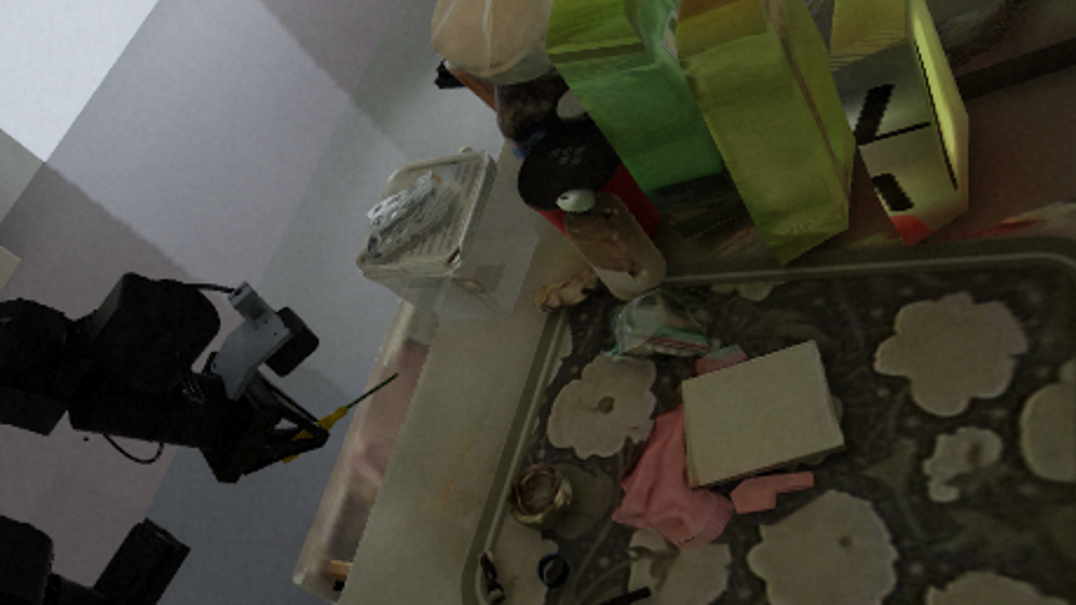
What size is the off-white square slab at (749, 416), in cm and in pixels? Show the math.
Physical size ≈ 9.7 cm
Endpoints: (687, 434), (831, 394)
Size in the image = √((831 − 687)² + (434 − 394)²) = 149 px
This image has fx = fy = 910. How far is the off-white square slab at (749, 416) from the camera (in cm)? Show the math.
Depth = focal length × physical size ÷ size in the image = 910 × 9.7 ÷ 149 = 59.2 cm
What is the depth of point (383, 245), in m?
0.783
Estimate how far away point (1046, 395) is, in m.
0.512
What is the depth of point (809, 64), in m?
0.620
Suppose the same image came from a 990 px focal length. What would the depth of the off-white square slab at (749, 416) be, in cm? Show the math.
Depth = focal length × physical size ÷ size in the image = 990 × 9.7 ÷ 149 = 64.4 cm
